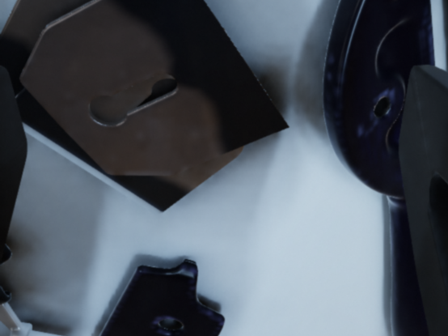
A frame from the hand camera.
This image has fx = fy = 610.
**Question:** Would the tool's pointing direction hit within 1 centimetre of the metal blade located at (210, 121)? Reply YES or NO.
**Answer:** NO

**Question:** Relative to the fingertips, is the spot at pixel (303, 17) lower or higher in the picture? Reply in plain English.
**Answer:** The spot at pixel (303, 17) is higher in the picture.

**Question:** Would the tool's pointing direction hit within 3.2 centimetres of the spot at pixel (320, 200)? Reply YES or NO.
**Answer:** NO

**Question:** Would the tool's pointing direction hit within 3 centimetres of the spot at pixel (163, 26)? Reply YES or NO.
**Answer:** YES

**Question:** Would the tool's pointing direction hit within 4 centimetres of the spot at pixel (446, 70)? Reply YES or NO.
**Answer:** NO

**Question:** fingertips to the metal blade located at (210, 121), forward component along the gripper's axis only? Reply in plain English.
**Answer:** To be level with the metal blade located at (210, 121), the gripper must still advance 3.8 centimetres.

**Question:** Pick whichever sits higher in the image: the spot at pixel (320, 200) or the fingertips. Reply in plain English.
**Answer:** In the image, the fingertips appear higher than the spot at pixel (320, 200).

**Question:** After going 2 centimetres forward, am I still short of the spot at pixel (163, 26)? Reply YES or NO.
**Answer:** YES

